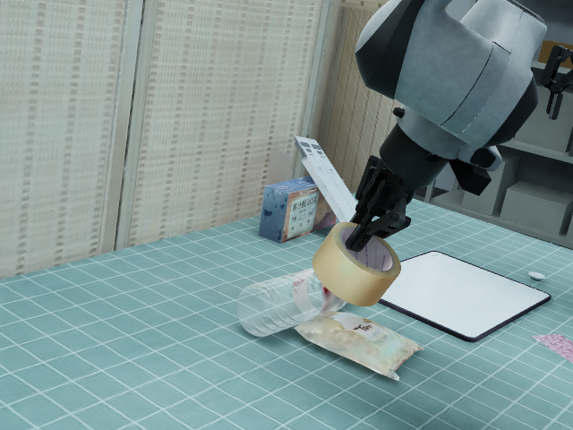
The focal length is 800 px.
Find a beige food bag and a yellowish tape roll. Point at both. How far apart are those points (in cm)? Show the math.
Beige food bag: at (383, 345), depth ≈ 96.6 cm
Yellowish tape roll: at (379, 266), depth ≈ 99.9 cm
Gap in the image plane ≈ 9.3 cm
Depth gap = 99.9 - 96.6 = 3.3 cm
Total distance = sqrt(gap in the image plane^2 + depth gap^2) = sqrt(9.3^2 + 3.3^2) = 9.9 cm
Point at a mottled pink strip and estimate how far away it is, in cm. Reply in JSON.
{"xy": [558, 341], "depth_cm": 113.8}
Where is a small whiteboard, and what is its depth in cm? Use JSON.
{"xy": [463, 291], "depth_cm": 125.1}
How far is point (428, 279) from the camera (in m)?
1.28
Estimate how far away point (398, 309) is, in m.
1.14
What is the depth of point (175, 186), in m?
1.28
